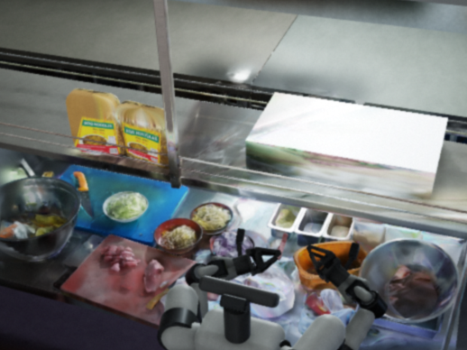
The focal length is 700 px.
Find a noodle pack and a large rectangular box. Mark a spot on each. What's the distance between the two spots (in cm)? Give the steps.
Noodle pack: at (100, 119), depth: about 205.7 cm
Large rectangular box: at (285, 148), depth: about 199.8 cm
Offset in the image plane: about 54.9 cm
Depth offset = 205.7 - 199.8 = 5.9 cm
Total distance = sqrt(offset in the image plane^2 + depth offset^2) = sqrt(54.9^2 + 5.9^2) = 55.2 cm
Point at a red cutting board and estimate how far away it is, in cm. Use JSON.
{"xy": [124, 283], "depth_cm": 239.8}
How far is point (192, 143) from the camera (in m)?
2.196
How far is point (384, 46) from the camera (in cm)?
349.6
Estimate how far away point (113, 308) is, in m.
2.311
